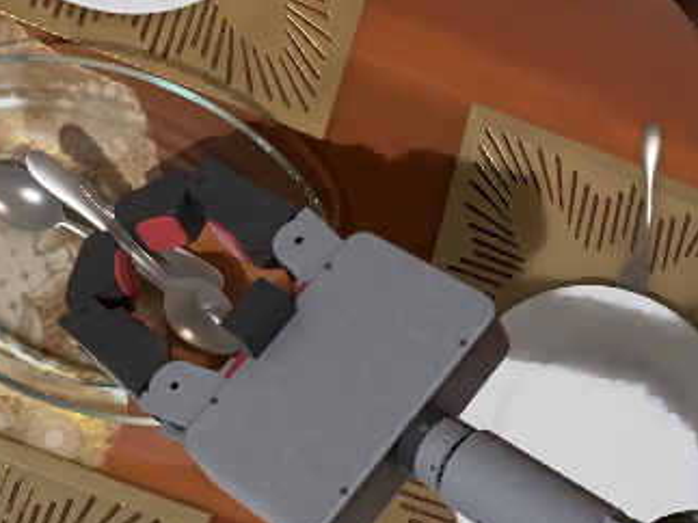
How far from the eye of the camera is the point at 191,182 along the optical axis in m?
1.023

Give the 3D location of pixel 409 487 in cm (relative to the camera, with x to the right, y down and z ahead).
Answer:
(4.3, 16.6, 115.3)

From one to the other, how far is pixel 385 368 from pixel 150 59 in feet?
1.221

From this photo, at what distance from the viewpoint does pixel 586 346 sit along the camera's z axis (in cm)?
121.5

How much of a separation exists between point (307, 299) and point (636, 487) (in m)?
0.393

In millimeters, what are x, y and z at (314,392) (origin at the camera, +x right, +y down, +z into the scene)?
(-21, 76, 901)

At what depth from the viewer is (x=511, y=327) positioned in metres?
1.184

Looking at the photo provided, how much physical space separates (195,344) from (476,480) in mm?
292

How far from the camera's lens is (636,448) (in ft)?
3.996

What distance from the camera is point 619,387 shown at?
1.223 m

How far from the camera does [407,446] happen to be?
2.858 ft

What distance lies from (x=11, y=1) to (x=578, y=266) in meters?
0.487

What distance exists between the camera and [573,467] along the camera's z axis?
3.926 feet

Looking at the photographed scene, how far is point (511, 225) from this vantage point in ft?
4.019
